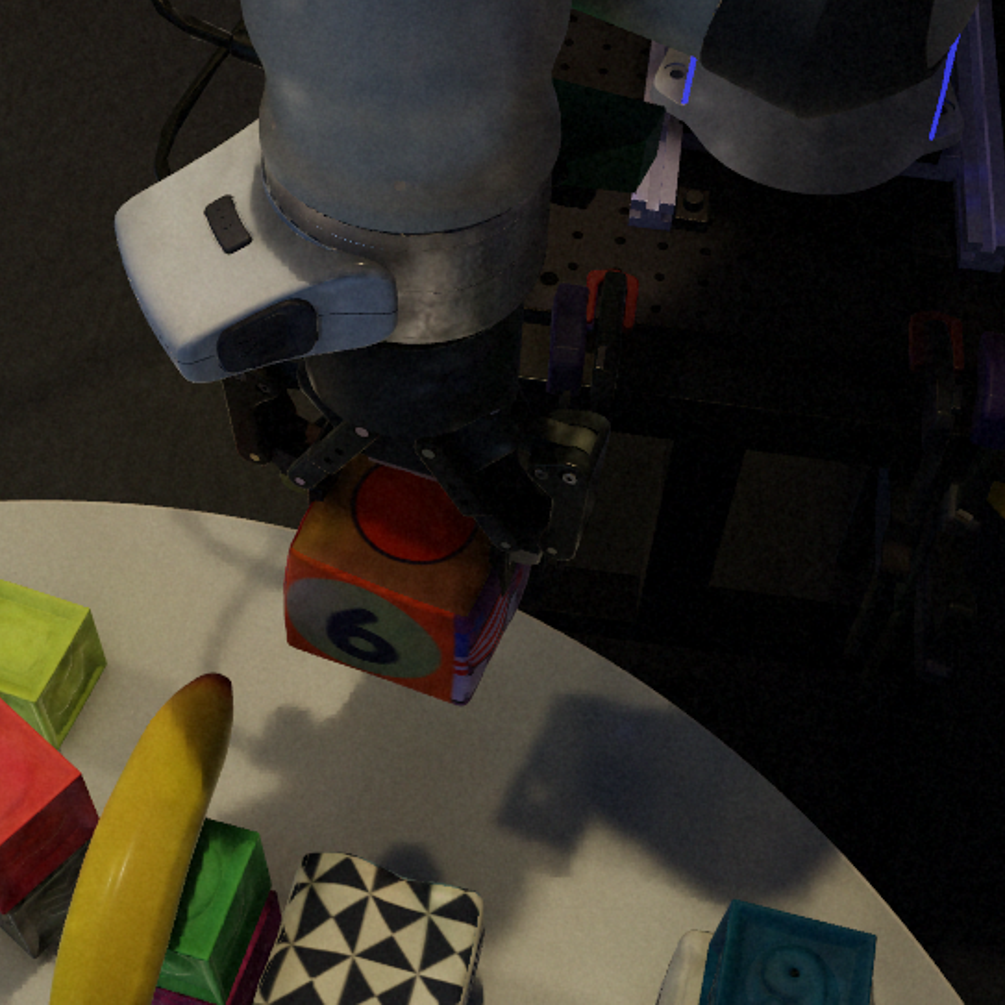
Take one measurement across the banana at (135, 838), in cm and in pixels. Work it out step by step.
Physical span ~ 3.7 cm
Edge pixels: (96, 827), (192, 856)
Span in the image = sqrt((192 - 96)**2 + (856 - 827)**2) = 100 px
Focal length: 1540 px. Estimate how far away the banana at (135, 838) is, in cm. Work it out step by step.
Distance from the camera = focal length * physical span / span in the image = 1540 * 3.7 / 100 = 57.0 cm
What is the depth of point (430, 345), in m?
0.47
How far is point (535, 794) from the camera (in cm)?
74.1
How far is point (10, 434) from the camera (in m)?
1.79
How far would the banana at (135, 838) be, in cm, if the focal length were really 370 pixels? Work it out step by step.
Distance from the camera = focal length * physical span / span in the image = 370 * 3.7 / 100 = 13.7 cm
